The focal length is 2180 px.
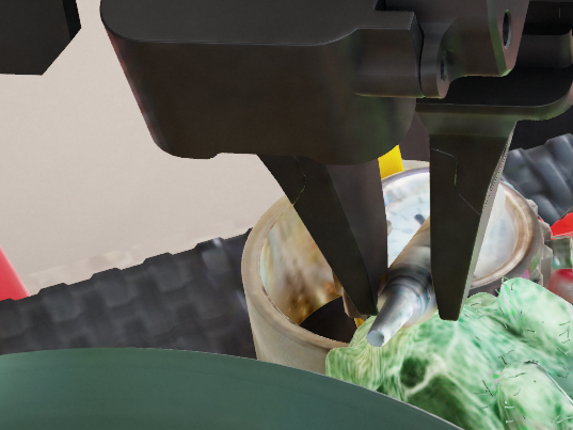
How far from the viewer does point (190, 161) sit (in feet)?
6.168

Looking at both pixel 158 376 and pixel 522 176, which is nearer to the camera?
pixel 158 376

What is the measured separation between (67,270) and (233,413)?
1491mm

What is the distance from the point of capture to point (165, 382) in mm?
307

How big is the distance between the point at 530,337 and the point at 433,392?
0.030 m

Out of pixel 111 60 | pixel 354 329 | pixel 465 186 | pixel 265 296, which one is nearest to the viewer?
pixel 465 186

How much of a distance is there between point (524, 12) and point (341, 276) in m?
0.116

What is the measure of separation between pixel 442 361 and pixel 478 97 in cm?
16.3

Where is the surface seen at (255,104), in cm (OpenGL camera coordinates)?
(-0.5, 1.8, -36.1)

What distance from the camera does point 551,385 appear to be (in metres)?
0.553

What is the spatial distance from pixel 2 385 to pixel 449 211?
0.158m

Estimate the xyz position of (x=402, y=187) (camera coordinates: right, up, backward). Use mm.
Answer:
(34, 8, -633)

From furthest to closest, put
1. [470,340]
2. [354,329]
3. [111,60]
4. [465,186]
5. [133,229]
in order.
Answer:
1. [111,60]
2. [133,229]
3. [354,329]
4. [470,340]
5. [465,186]

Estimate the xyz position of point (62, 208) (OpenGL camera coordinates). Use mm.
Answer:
(-190, 5, -1847)

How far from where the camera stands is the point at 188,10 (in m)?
0.357

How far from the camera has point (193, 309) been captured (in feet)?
2.335

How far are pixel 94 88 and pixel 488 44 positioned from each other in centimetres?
163.5

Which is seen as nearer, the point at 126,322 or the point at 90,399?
the point at 90,399

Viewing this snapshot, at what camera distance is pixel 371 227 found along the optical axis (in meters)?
0.470

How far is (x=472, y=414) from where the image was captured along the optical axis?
1.844 ft

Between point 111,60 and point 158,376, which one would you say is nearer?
point 158,376

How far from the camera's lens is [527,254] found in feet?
2.000

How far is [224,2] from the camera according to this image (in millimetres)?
356
